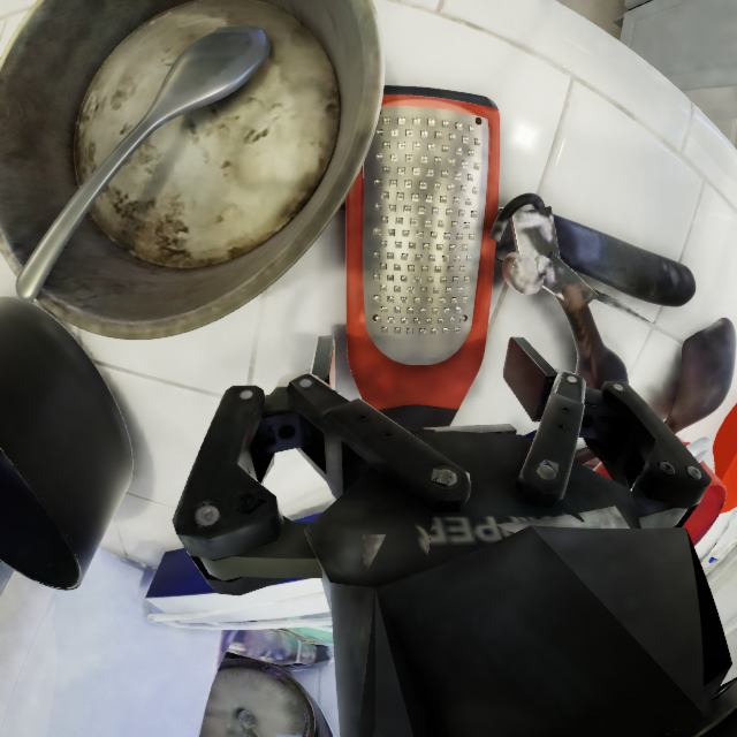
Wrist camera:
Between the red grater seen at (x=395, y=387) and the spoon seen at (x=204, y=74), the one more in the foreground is the spoon.
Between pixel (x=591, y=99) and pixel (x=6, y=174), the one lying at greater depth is pixel (x=591, y=99).
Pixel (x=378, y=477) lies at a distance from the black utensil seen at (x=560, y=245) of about 13.7 cm.
